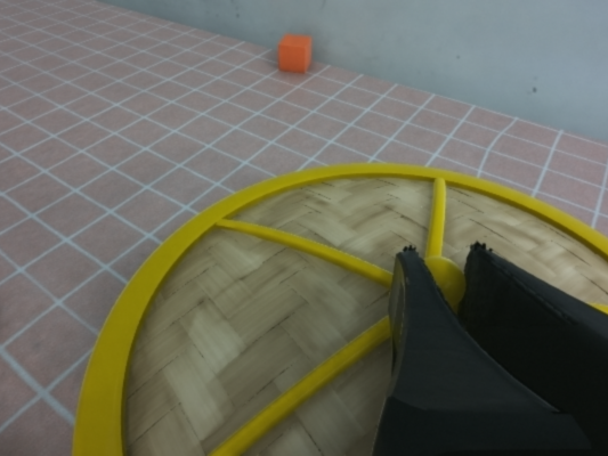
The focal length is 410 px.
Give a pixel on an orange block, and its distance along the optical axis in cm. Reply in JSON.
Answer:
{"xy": [292, 47], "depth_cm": 49.7}

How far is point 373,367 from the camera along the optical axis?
11.5 centimetres

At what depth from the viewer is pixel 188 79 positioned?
501 mm

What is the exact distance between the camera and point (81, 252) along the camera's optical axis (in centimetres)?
30.0

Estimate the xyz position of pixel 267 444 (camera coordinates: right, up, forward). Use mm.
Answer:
(-10, -56, 106)

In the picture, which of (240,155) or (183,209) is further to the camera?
(240,155)

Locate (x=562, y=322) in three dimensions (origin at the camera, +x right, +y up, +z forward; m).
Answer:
(0.051, -0.019, 0.081)

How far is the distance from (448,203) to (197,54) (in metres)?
0.48

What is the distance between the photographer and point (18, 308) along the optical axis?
264 mm

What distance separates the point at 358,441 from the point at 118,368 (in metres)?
0.08

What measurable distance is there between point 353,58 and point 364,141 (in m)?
0.18

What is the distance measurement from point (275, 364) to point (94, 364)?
0.06 metres

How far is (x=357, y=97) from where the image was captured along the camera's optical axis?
1.560 feet

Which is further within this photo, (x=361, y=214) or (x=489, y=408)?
(x=361, y=214)

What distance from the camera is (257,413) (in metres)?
0.11

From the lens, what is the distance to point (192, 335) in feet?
0.44

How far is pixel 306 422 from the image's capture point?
0.11m

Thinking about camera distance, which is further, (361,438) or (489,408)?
(361,438)
